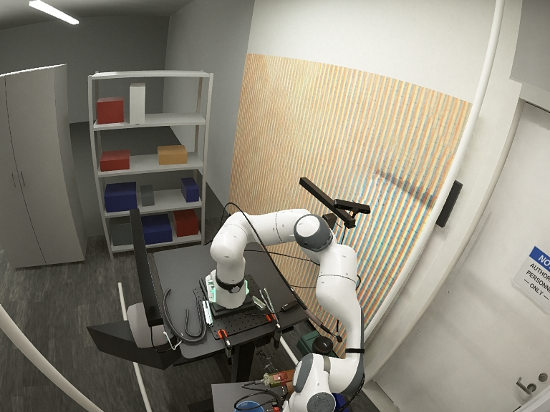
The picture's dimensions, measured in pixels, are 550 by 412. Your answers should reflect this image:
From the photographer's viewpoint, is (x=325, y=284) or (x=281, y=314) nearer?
(x=325, y=284)

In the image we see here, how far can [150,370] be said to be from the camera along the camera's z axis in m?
1.671

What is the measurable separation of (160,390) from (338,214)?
1.665m

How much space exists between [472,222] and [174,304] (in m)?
1.376

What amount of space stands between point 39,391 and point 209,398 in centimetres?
129.4

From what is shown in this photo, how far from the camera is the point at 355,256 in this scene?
2.549 ft

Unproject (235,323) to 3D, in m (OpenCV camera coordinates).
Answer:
(-0.164, 0.496, 1.116)

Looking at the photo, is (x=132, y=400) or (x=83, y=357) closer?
(x=132, y=400)

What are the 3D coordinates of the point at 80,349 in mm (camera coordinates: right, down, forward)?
(-1502, 1109, 1628)

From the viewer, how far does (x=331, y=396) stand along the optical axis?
54.0 centimetres

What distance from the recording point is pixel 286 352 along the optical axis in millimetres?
2021

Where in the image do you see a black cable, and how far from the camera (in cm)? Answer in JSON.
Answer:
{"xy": [190, 340], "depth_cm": 99.1}

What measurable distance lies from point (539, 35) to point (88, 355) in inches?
125.50

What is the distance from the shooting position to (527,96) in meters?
0.723

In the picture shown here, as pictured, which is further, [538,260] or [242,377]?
[242,377]

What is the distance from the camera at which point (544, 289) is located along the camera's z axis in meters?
0.803

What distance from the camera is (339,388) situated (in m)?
0.596

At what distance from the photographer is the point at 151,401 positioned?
146.1 centimetres
